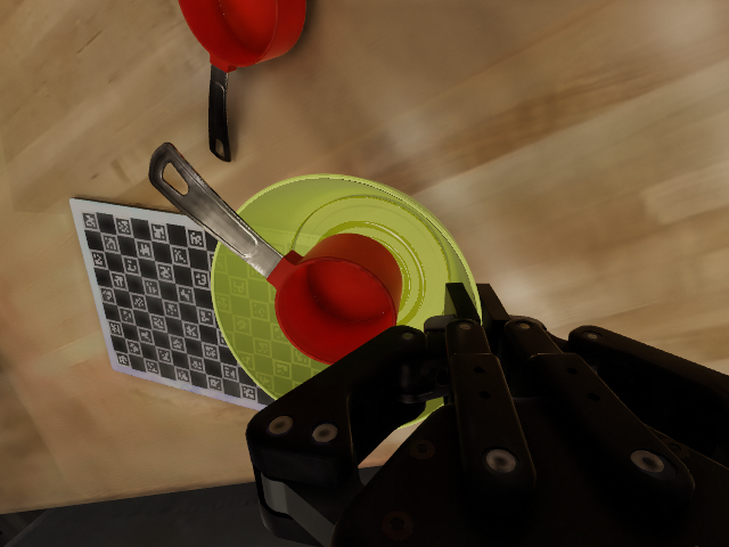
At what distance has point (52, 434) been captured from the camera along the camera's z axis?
576 mm

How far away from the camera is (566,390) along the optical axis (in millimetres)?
86

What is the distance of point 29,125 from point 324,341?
15.09 inches

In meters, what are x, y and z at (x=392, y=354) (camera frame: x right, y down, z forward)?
(0.008, 0.022, 0.108)

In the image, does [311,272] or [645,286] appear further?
[645,286]

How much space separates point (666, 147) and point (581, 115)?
5.2 cm

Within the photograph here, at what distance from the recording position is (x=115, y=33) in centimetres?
31.2

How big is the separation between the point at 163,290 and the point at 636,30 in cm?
41.6

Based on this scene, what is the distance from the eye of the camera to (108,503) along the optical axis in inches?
38.49

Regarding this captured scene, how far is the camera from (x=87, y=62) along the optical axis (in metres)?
0.33

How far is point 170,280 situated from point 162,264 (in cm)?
1.7

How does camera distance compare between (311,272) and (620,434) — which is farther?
(311,272)

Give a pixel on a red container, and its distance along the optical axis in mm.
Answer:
(313, 317), 195 mm

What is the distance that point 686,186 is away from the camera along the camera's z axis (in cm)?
22.7

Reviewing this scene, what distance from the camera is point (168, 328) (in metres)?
0.41

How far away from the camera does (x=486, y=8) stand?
228 millimetres

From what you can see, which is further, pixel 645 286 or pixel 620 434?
pixel 645 286

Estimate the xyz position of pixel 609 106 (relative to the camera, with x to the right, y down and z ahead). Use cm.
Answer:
(14.5, -9.9, 22.5)
